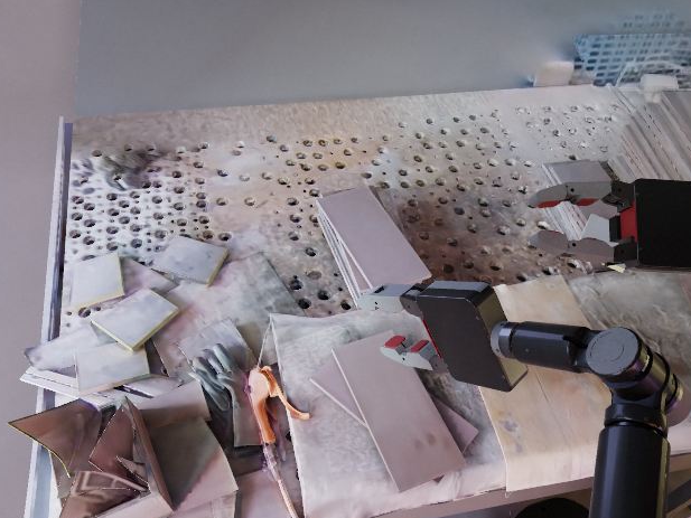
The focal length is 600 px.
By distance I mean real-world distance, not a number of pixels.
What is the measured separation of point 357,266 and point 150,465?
518mm

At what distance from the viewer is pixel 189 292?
1201mm

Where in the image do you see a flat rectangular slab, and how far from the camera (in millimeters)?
[360,225], 1237 millimeters

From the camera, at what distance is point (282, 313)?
1186 millimetres

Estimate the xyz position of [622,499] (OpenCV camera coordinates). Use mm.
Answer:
(257, 224, 562)

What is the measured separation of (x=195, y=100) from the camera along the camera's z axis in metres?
1.635

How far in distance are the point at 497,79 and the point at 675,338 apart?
96.4 cm

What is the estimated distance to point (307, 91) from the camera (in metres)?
1.706

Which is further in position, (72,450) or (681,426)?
(681,426)

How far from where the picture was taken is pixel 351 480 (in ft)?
3.106

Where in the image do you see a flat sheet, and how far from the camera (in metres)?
(203, 480), 0.946 metres

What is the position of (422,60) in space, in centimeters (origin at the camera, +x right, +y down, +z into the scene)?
(23.7, -60.8, 185.9)

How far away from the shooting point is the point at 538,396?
1068 millimetres

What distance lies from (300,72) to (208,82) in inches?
10.58

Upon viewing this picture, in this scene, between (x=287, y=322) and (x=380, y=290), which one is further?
(x=287, y=322)

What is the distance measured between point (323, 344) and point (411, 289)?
0.945 feet

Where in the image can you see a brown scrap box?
[129,483]

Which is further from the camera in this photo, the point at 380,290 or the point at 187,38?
the point at 187,38

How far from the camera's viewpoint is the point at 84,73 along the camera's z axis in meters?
1.672

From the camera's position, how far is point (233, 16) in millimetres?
1938
